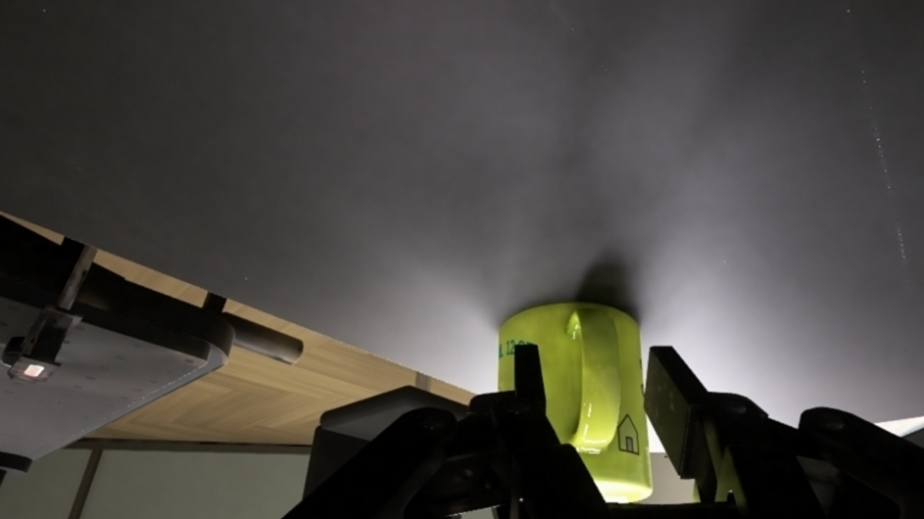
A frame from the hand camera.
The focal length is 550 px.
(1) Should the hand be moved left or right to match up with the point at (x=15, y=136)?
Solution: left
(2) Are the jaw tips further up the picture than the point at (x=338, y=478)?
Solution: yes
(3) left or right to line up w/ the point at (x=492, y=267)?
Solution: left
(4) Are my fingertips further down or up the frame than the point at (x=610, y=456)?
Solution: up
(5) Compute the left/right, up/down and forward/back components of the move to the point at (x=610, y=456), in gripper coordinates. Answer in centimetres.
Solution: right 2.5 centimeters, down 7.9 centimeters, forward 7.4 centimeters
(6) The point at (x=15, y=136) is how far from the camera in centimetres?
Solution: 20.3 centimeters
